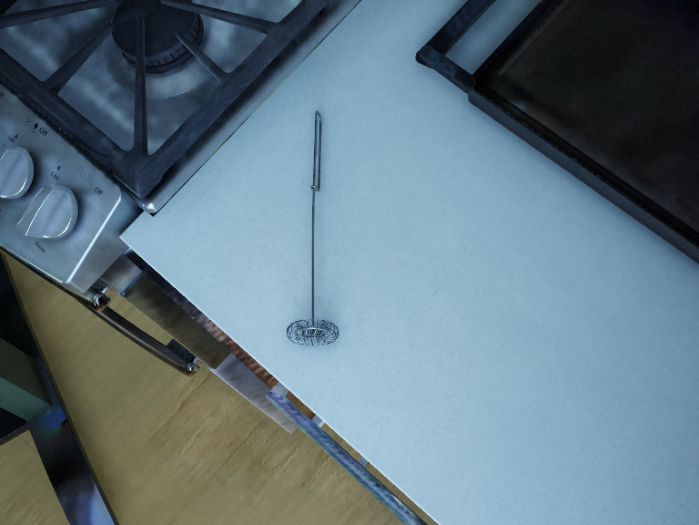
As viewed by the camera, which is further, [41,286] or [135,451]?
[41,286]

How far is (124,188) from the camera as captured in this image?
0.930 metres

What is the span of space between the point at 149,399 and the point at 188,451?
0.129m

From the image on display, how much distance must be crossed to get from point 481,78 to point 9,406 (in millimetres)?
1099

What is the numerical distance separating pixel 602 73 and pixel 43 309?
1375 mm

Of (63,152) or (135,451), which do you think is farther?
(135,451)

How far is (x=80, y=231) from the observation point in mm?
918

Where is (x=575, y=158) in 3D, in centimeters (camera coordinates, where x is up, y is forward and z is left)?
(9.1, 85.2, -19.8)

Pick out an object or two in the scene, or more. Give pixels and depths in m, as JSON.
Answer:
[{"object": "long metal bar", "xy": [335, 449], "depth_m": 0.896}, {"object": "range knob", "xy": [51, 204], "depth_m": 0.904}]

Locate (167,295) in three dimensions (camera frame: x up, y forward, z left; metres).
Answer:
(-0.037, 1.079, 0.201)

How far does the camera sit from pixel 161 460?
178.4cm

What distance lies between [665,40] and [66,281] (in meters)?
0.593

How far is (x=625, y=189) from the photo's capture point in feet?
2.737

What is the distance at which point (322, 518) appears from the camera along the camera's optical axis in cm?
169.7

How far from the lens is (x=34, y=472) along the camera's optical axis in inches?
71.64

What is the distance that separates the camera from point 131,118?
1.011m

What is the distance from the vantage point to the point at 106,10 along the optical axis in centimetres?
106.6

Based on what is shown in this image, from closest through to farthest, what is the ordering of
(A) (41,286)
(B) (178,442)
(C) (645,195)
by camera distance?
(C) (645,195), (B) (178,442), (A) (41,286)
